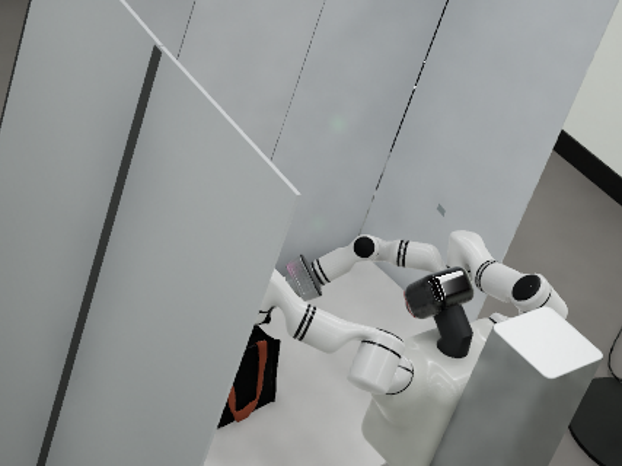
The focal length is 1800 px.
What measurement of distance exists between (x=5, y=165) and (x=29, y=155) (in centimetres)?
10.1

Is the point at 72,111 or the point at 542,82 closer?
the point at 72,111

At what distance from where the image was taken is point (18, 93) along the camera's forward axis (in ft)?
10.98

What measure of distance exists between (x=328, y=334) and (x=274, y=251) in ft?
1.86

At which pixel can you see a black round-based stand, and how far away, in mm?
(593,430), 5437 mm

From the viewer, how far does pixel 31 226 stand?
3379 millimetres

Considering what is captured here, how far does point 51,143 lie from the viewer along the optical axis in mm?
3272

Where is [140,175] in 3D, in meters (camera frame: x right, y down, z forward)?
(-0.287, -0.097, 3.039)

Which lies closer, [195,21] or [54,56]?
[54,56]

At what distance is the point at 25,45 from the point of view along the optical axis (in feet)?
10.82

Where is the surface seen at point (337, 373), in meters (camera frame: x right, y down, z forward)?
(0.060, 0.323, 4.145)

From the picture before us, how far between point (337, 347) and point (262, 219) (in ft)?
1.97

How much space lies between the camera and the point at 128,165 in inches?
120.48

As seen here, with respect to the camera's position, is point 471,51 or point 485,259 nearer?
point 485,259

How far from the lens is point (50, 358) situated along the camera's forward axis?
3.39 metres

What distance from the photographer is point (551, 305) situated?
3.62 m

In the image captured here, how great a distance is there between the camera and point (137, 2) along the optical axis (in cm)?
345.2

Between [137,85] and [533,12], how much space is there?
1.28m
